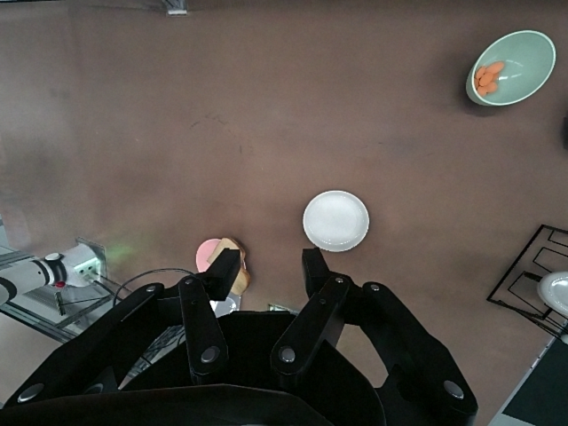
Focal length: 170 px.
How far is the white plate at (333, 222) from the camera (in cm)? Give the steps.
Real span ~ 18.5 cm
Opposite edges: (303, 220), (368, 220)
Apparent span = 368 - 303 = 65 px
Depth = focal length * real span / apparent span = 170 * 18.5 / 65 = 48.4 cm
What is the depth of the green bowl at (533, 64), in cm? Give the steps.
Real span ~ 12.1 cm
Opposite edges: (488, 47), (533, 92)
Apparent span = sqrt((533 - 488)**2 + (92 - 47)**2) = 64 px
Depth = focal length * real span / apparent span = 170 * 12.1 / 64 = 32.1 cm
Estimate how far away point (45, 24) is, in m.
0.623
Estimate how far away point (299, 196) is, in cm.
53.6
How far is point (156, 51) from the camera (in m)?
0.547
